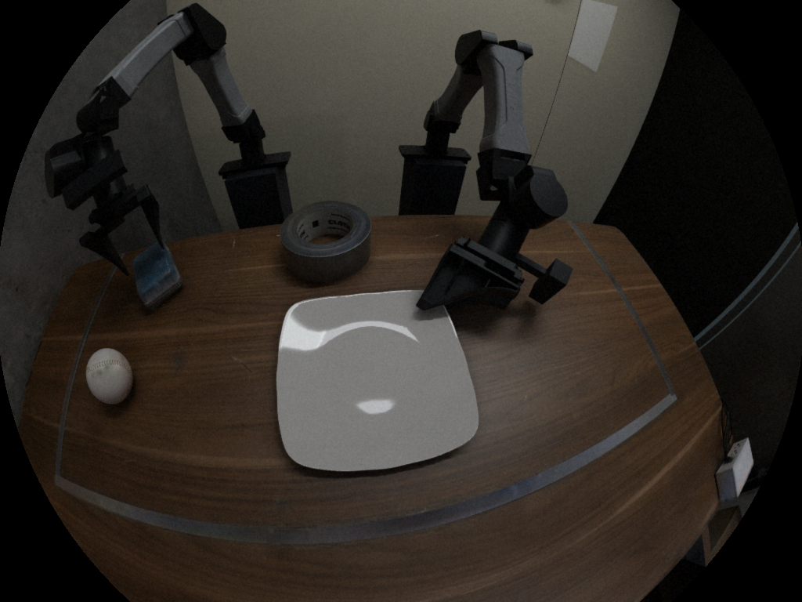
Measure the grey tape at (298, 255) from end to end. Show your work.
Physical size ≈ 12.8 cm
Edge pixels: (281, 241), (371, 241)
Apparent size = 371 - 281 = 90 px
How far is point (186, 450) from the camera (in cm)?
22.0
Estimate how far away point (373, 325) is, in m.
0.343
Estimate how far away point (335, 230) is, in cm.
44.6
